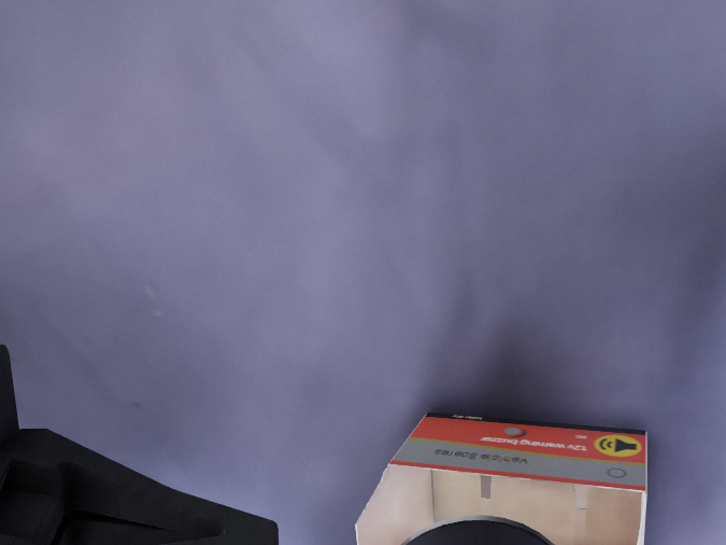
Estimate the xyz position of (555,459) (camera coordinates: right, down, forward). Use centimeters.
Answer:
(6.2, 6.0, 19.7)

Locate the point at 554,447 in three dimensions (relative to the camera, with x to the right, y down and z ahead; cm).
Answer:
(6.4, 5.8, 20.5)

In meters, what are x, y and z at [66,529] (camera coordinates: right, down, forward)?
(-0.085, 0.076, 0.200)

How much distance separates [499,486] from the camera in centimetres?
23.5

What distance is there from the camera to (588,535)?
225 mm

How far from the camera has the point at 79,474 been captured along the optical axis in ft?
0.65

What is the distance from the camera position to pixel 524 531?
0.490 feet

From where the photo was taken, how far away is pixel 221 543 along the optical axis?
183 mm

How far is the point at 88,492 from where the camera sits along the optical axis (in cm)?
20.0

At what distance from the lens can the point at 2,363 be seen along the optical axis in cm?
19.9

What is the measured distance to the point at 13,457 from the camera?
0.19 metres

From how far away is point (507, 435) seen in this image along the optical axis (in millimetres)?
217
